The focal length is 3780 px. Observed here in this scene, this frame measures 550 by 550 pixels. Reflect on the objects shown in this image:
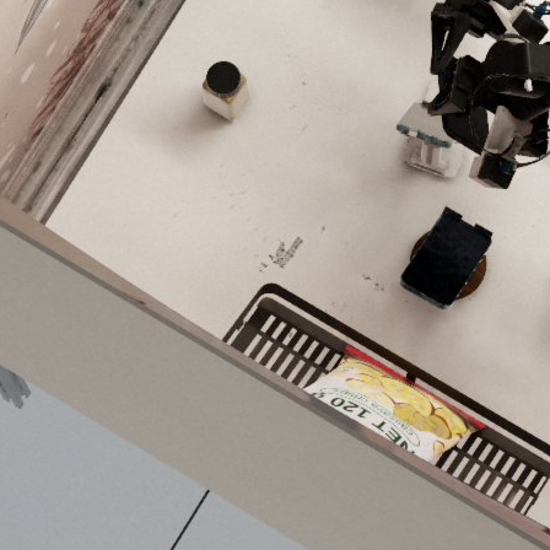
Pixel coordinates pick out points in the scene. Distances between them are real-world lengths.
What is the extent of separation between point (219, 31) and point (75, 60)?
18.6 centimetres

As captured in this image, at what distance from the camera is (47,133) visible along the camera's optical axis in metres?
4.83

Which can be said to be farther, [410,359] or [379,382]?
[410,359]

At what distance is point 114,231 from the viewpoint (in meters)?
4.75

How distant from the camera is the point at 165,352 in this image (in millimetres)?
3936

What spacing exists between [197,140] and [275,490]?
56.3cm

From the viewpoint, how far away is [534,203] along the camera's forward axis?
473.8 centimetres

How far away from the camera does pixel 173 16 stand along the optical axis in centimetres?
486.7

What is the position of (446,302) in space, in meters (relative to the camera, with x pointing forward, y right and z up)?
(4.579, 0.207, -0.033)

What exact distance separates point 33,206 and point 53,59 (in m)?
0.23

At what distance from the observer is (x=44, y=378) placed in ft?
15.35

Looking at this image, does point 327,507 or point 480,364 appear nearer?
point 327,507

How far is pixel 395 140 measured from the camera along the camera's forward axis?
4.76m

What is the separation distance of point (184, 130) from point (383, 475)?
1.02 m

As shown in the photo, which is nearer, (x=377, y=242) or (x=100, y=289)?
(x=100, y=289)

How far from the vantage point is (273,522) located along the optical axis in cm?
469.0

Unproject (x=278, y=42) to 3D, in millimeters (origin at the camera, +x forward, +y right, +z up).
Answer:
(4798, 4, 295)
